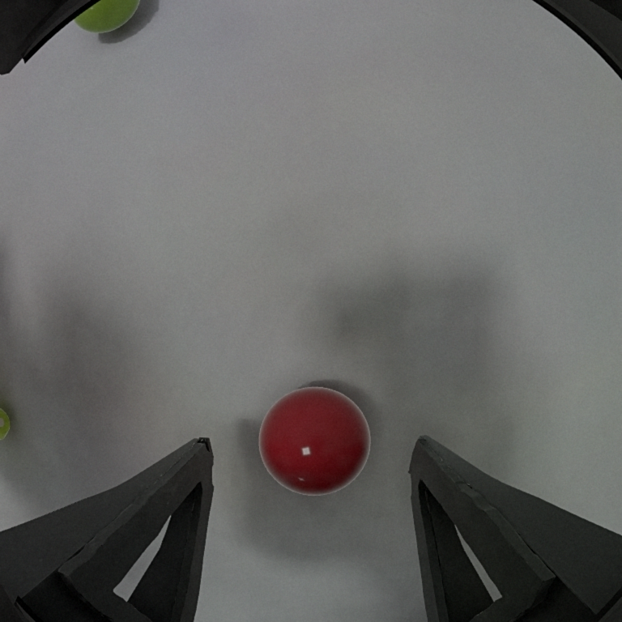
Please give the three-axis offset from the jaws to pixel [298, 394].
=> 0.1 in to the left / 0.7 in up / 0.4 in forward
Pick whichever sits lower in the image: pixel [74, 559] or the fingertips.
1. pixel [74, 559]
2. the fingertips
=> 1
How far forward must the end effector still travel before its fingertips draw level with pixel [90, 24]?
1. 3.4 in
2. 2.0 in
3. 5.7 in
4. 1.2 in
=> 2
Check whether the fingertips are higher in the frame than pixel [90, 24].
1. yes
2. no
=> 2
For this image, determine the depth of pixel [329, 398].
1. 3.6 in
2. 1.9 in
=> 1
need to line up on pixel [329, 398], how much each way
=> 0.2 in to the right / 0.7 in up
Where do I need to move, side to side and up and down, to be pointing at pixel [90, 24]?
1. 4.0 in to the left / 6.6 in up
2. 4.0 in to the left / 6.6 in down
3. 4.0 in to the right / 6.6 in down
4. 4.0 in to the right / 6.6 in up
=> 1
